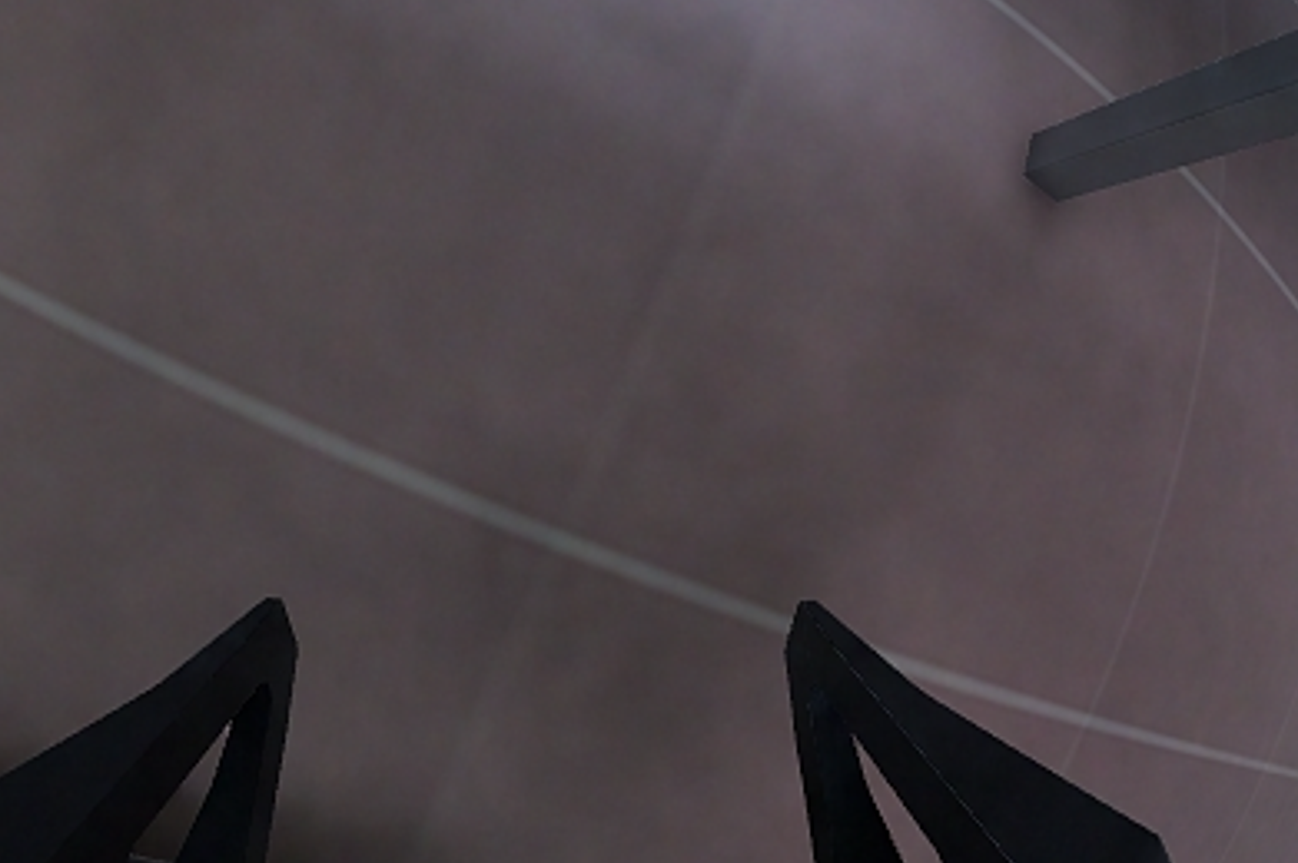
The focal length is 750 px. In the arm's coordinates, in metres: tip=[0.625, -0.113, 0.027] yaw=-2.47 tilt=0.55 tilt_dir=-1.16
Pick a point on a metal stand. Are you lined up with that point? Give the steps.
Metal stand: pixel (1150, 121)
Where the gripper would land: (489, 513)
Offset right in the picture ≈ 0.236 m
Offset up in the picture ≈ 0.142 m
Picture right, in the arm's axes = (cos(yaw), sin(yaw)) = (cos(-2.47), sin(-2.47)) = (-0.783, -0.622)
Picture up, in the arm's axes = (-sin(yaw), cos(yaw)) = (0.622, -0.783)
Move = offset right × picture right + offset up × picture up = 0.236 × (-0.783, -0.622) + 0.142 × (0.622, -0.783) = (-0.096, -0.258) m
New position = tip + move = (0.625, -0.113) + (-0.096, -0.258) = (0.529, -0.371) m
Distance to move = √((-0.096)² + (-0.258)²) = 0.275 m
Lined up (within 0.02 m)? 0.275 ≥ 0.02, so no
